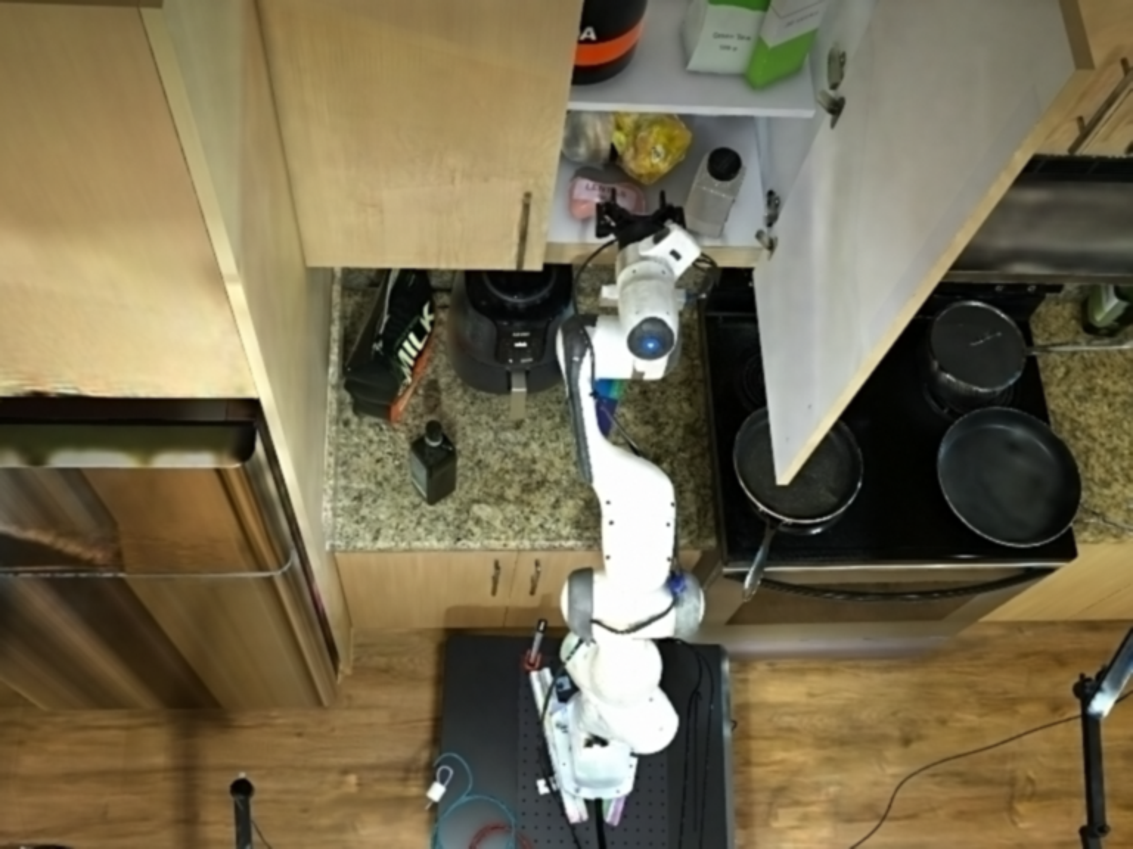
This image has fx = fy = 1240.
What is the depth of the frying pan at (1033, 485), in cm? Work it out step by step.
Physical size ≈ 27.9 cm
Edges: (976, 532), (1073, 455)
Size in pixels = √((1073 - 976)² + (532 - 455)²) = 124 px
Depth = focal length × physical size / size in pixels = 1240 × 27.9 / 124 = 279.0 cm
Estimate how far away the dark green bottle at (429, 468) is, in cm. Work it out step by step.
Physical size ≈ 9.1 cm
Edges: (411, 468), (456, 468)
Size in pixels = 456 - 411 = 45 px
Depth = focal length × physical size / size in pixels = 1240 × 9.1 / 45 = 250.8 cm
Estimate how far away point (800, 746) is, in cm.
339.4
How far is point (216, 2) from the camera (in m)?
1.265
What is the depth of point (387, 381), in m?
2.477
